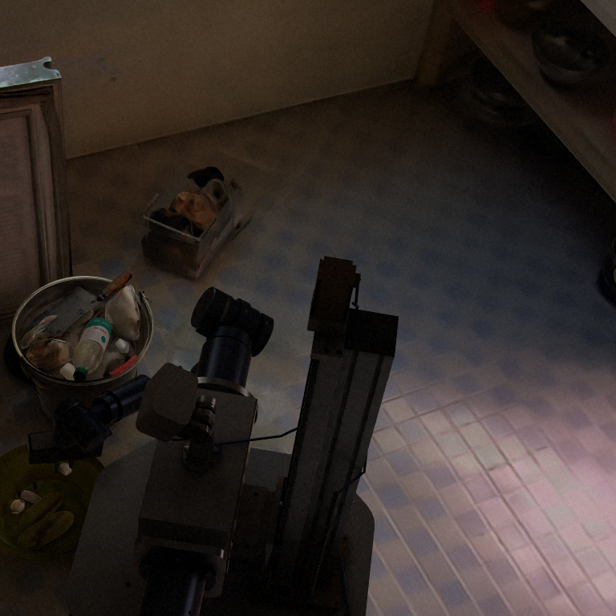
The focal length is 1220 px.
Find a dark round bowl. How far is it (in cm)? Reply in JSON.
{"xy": [568, 59], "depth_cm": 378.2}
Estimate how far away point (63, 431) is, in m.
2.616
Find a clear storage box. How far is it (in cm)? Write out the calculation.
Position in the image: (174, 249)
Opposite edges: (165, 270), (208, 171)
Span in pixels = √((208 − 165)² + (270 − 171)²) = 108 px
True span ≈ 30.9 cm
Depth = focal length × true span ÷ span in pixels = 1220 × 30.9 ÷ 108 = 349.1 cm
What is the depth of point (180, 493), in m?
2.161
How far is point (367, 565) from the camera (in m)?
2.529
